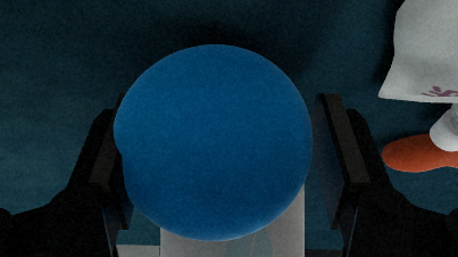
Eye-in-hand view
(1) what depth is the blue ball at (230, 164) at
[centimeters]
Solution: The depth is 9.2 centimeters.
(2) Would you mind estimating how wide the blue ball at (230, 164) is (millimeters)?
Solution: Close to 53 millimeters.
